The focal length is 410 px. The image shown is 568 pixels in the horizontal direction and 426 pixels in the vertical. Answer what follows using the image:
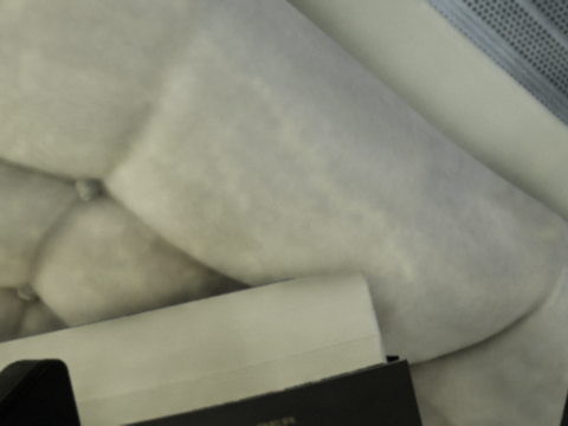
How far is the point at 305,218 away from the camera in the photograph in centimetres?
11.5

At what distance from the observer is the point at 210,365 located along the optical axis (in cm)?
10.8

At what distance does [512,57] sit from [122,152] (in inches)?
13.47

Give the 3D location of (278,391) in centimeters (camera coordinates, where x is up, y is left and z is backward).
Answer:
(-4.0, 0.1, -9.3)

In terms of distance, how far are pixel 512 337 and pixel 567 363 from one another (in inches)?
1.04

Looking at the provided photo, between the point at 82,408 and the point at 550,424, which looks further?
the point at 550,424

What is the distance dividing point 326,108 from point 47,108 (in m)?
0.067

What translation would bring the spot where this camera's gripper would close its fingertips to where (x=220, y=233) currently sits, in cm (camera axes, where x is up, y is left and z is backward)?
(2.1, 2.5, -4.4)

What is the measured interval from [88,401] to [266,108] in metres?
0.087

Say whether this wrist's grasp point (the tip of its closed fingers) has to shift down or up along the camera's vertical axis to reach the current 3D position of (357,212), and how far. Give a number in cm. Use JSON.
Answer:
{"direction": "up", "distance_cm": 2.7}

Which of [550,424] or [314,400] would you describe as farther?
[550,424]

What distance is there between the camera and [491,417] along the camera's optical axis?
156mm

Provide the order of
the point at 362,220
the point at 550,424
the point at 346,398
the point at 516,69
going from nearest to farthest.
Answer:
the point at 346,398 < the point at 362,220 < the point at 550,424 < the point at 516,69

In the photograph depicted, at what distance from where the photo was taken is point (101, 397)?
110mm

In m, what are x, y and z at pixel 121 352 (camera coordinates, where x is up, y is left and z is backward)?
(-0.040, 0.046, -0.124)

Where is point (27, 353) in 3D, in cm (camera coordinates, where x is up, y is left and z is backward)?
(-4.4, 8.0, -13.8)

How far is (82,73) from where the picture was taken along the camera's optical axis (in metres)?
0.098

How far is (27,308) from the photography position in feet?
0.513

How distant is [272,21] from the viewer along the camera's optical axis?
0.113 m

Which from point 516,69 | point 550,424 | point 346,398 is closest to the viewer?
point 346,398

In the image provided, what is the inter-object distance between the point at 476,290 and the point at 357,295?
0.049 m

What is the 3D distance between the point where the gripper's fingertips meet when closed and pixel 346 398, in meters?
0.025

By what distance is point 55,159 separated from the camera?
0.374ft

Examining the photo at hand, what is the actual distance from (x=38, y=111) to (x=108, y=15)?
2.8 cm

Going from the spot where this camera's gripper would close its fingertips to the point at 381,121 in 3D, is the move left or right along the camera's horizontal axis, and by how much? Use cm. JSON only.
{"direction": "right", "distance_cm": 2.2}

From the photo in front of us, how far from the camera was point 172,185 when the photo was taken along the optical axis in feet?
0.372

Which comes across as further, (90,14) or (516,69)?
(516,69)
